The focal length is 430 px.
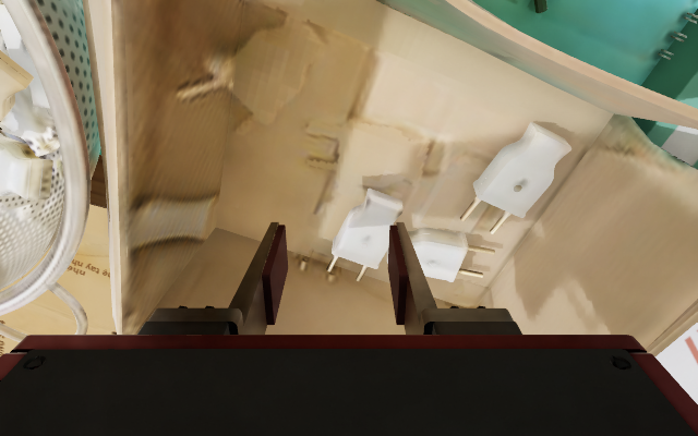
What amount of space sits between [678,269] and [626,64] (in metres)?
0.101

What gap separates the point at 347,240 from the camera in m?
0.239

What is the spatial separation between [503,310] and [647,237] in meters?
0.082

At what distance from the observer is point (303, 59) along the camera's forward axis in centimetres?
19.8

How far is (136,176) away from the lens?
14.4 centimetres

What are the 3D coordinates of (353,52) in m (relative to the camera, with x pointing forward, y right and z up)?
(0.195, 0.002, 0.075)

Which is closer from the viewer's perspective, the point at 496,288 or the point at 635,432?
the point at 635,432

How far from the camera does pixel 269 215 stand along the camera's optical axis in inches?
9.89

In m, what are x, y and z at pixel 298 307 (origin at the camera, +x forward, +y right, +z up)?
(0.233, -0.028, -0.049)

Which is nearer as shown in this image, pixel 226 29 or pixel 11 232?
pixel 226 29

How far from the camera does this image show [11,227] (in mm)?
225

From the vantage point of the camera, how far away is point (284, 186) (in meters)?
0.239

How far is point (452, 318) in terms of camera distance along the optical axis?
121 millimetres

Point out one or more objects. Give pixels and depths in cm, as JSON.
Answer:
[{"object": "white plug", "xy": [368, 228], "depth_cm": 23.5}]

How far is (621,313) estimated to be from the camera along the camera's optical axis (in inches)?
6.55

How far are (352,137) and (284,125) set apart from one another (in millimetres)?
35

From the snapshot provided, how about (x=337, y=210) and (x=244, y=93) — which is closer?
(x=244, y=93)

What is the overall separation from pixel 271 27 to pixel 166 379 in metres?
0.154
